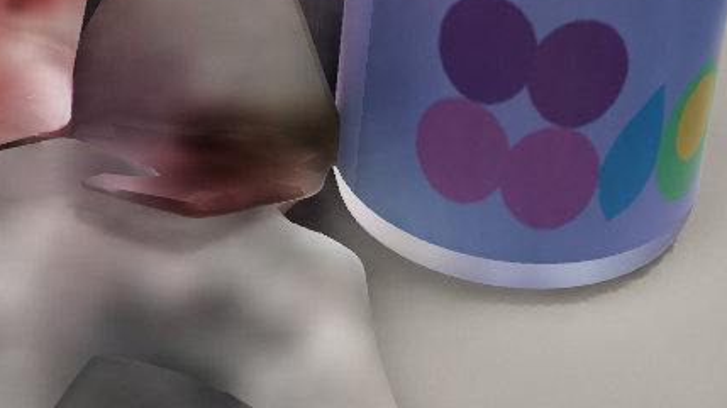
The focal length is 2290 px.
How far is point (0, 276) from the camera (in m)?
0.358
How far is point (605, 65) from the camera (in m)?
0.351
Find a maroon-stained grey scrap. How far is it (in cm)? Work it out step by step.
Position in the image: (195, 80)
Edges: (76, 64), (328, 87)
Span in the image = √((328 − 76)² + (87 − 64)²) = 253 px
True span ≈ 4.2 cm
Distance from the camera = focal length × true span ÷ span in the image = 2290 × 4.2 ÷ 253 = 38.0 cm
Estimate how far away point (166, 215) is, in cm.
37.1
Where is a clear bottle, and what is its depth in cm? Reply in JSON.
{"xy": [551, 21], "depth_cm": 34.6}
